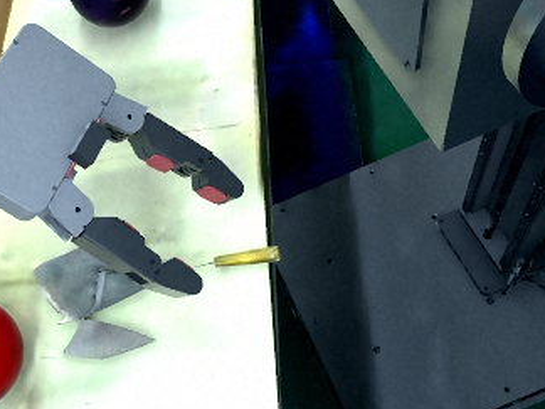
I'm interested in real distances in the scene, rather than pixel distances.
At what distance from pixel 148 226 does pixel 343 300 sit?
1.734 feet

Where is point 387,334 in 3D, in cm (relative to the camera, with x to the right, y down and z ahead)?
(20.3, 23.3, 120.4)

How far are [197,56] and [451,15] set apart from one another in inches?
23.73

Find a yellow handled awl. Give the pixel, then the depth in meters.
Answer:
(248, 256), 0.773 meters

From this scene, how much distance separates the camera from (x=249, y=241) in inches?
31.55

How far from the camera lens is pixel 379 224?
1307 mm

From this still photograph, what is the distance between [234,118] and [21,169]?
0.355 meters

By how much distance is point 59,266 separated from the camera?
0.783m

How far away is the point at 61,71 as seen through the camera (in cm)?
64.7

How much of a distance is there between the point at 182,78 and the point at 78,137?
0.321m

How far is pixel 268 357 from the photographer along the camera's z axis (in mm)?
732

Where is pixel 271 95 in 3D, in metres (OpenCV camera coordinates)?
(-0.006, -0.285, 1.702)

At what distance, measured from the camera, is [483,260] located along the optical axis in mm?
1236

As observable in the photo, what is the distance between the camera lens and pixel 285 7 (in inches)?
72.43

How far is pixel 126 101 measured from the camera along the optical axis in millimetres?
687
